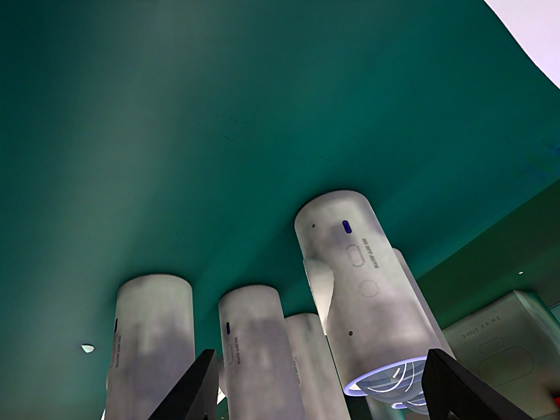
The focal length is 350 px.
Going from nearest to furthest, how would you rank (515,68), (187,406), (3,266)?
(187,406)
(515,68)
(3,266)

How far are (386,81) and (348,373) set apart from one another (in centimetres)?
12.7

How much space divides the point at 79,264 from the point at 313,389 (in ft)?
0.631

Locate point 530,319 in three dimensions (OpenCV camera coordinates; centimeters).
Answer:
(26.6, 11.6, 36.8)

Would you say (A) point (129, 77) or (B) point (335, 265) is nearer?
(A) point (129, 77)

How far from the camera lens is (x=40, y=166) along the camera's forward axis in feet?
0.487

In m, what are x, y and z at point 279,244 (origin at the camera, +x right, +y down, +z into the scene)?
(0.000, 0.022, 0.228)

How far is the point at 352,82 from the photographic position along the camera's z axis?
0.149 metres

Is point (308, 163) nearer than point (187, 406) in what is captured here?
No

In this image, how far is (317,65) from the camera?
140 mm

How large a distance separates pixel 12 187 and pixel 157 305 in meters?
0.097

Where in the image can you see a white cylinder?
[374, 286]

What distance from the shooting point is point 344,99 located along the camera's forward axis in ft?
0.507

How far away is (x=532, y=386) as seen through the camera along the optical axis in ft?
1.167

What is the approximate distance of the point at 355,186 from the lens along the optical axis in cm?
20.0

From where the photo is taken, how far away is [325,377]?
0.917ft

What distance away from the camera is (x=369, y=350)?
0.142 metres

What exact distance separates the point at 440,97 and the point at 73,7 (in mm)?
152
